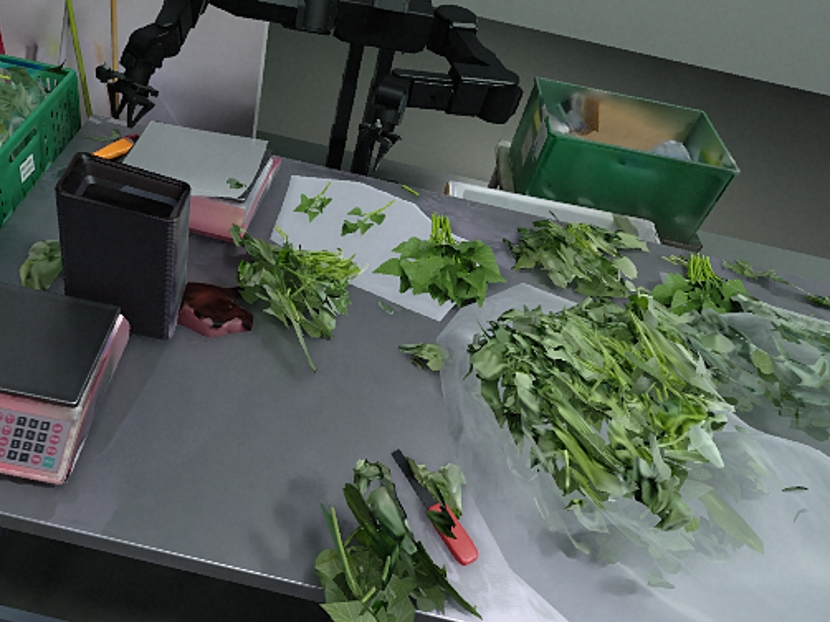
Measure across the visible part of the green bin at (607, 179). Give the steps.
Actual size ≈ 69.5 cm
Edge pixels: (518, 125), (727, 186)
Size in the image = √((727 − 518)² + (186 − 125)²) = 218 px
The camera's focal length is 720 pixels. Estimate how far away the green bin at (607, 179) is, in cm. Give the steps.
Depth = focal length × actual size / size in the image = 720 × 69.5 / 218 = 229.5 cm
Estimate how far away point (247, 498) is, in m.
1.13
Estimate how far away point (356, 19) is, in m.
1.98
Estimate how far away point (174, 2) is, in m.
1.67
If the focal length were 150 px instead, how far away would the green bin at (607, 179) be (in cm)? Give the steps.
Depth = focal length × actual size / size in the image = 150 × 69.5 / 218 = 47.8 cm
